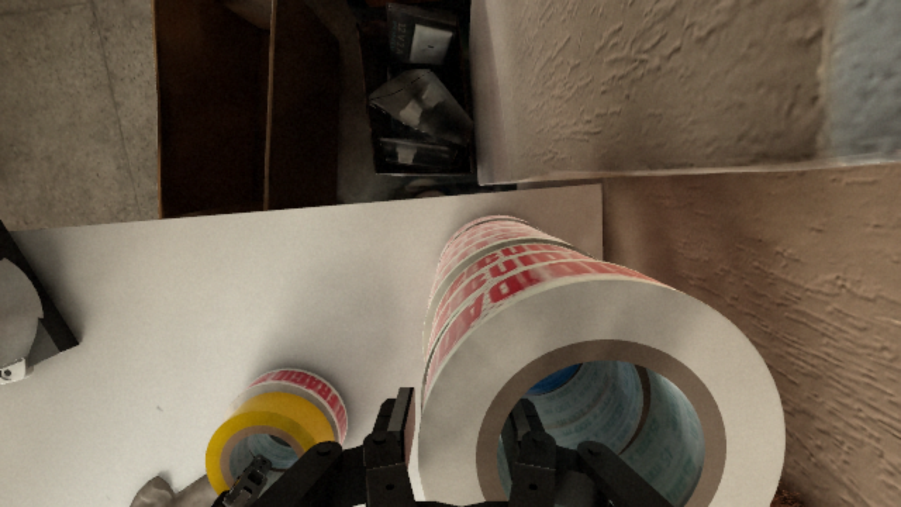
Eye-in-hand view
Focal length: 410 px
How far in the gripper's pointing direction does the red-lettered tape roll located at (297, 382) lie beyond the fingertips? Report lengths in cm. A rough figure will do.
~28 centimetres
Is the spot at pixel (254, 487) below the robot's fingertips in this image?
yes
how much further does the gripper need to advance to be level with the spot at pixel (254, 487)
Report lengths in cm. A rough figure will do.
~18 centimetres
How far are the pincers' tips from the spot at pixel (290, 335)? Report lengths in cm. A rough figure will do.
~38 centimetres
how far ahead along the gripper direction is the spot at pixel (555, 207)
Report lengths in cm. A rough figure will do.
~31 centimetres
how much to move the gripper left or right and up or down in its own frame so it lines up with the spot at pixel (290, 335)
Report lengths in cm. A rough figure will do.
20 centimetres left, 8 centimetres down
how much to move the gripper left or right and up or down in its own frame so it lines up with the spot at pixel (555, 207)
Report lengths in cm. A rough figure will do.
12 centimetres right, 8 centimetres up
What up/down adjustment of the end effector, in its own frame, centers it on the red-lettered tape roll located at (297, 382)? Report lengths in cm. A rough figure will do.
13 centimetres down
